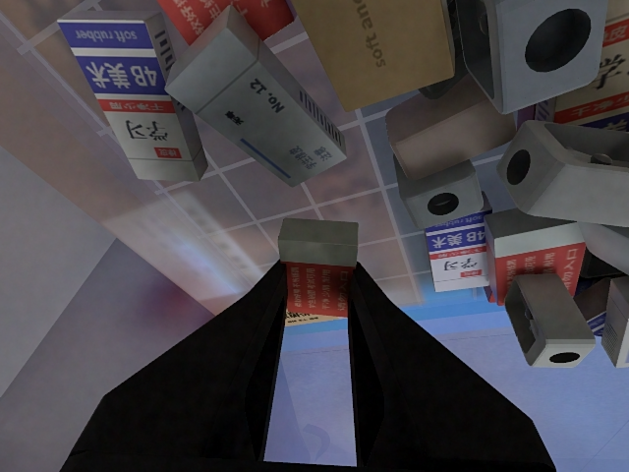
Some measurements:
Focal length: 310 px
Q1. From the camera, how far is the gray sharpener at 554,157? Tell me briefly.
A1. About 6.2 centimetres.

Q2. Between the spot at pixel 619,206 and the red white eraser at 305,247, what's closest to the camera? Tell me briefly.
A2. The spot at pixel 619,206, it seems.

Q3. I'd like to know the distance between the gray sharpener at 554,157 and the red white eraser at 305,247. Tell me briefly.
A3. Approximately 6.8 centimetres.

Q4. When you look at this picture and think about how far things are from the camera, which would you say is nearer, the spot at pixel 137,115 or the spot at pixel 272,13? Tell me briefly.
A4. Going with the spot at pixel 272,13.

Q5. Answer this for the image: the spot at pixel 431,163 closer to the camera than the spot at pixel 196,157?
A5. yes

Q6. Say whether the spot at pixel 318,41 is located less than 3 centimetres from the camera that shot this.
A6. no

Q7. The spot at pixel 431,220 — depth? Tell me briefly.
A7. It's 9.1 centimetres away.

